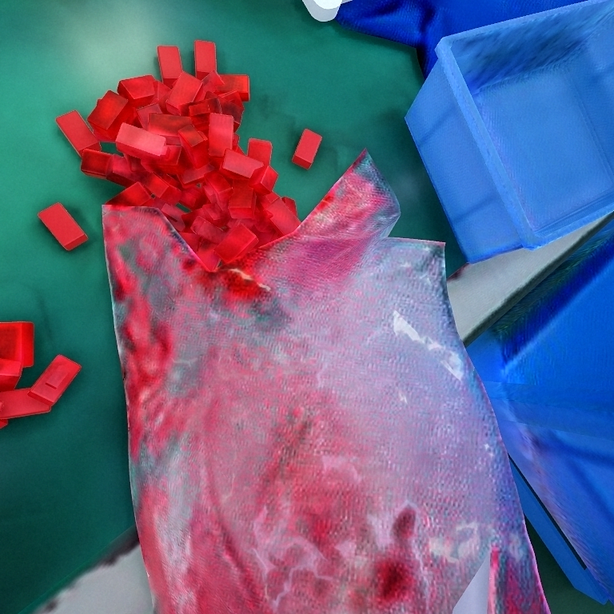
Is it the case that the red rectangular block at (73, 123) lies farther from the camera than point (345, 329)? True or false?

True.

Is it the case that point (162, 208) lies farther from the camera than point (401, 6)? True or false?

False.

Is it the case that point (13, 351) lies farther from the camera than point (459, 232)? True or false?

False.

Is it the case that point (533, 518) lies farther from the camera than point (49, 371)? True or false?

True.

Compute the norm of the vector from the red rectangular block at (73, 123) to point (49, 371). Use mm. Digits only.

128

